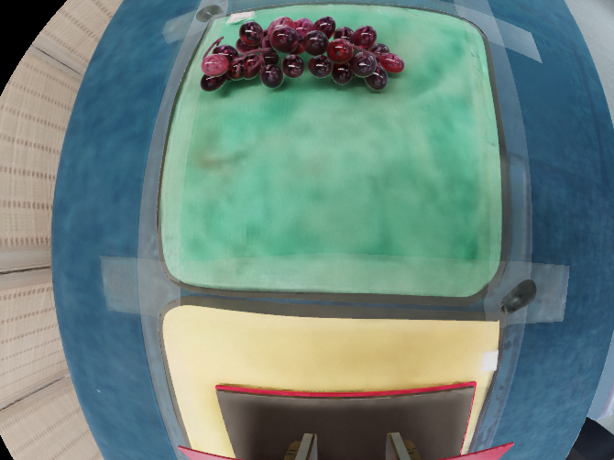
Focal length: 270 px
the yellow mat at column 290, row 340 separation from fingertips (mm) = 94
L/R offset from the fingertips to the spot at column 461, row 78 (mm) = right 96
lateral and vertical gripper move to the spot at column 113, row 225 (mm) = left 232, then up 152
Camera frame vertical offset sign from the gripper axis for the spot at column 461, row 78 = up
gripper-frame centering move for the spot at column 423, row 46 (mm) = right 65, then up 303
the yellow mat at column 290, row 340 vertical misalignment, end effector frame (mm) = up 57
